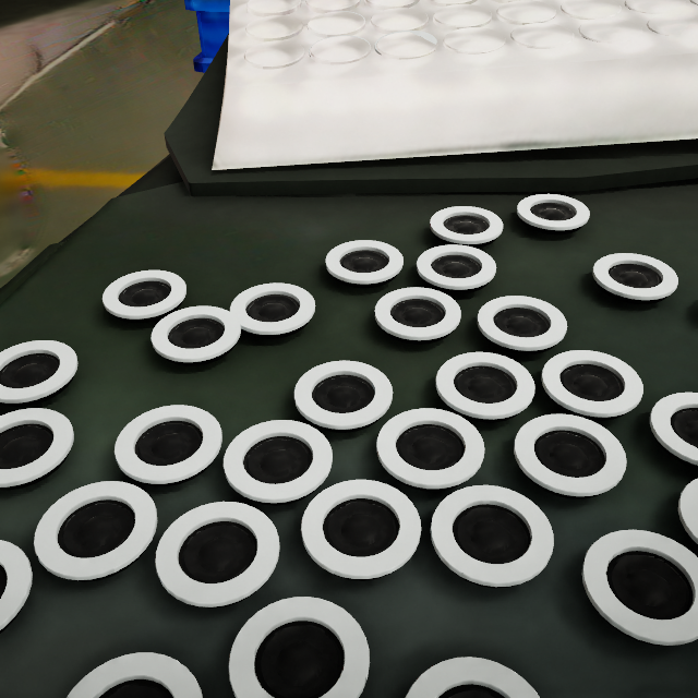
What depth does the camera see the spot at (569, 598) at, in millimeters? Close to 159 millimeters.
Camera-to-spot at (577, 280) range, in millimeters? It's 255 millimeters away.
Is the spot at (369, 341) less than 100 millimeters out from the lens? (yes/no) No
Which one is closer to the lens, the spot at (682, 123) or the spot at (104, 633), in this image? It's the spot at (104, 633).
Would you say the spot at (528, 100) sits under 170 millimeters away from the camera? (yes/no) No
